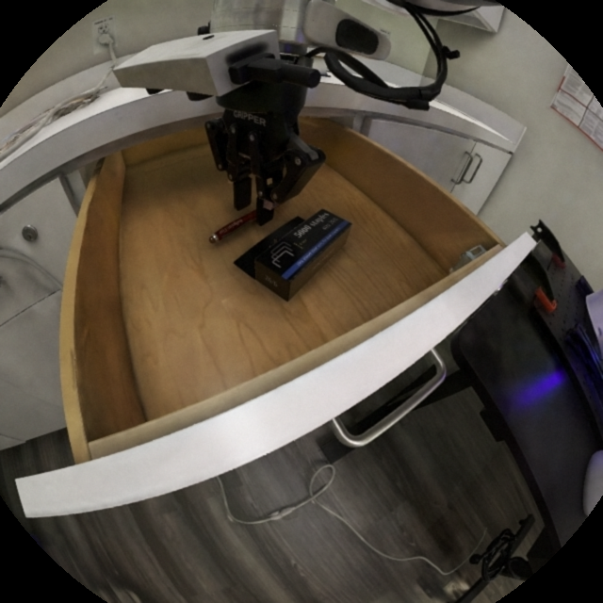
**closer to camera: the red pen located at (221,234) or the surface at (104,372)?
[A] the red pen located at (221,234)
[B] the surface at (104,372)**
[B] the surface at (104,372)

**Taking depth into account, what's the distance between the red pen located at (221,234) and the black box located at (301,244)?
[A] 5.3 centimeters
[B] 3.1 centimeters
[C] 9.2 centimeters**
[C] 9.2 centimeters

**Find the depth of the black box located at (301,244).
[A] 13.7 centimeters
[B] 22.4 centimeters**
[B] 22.4 centimeters

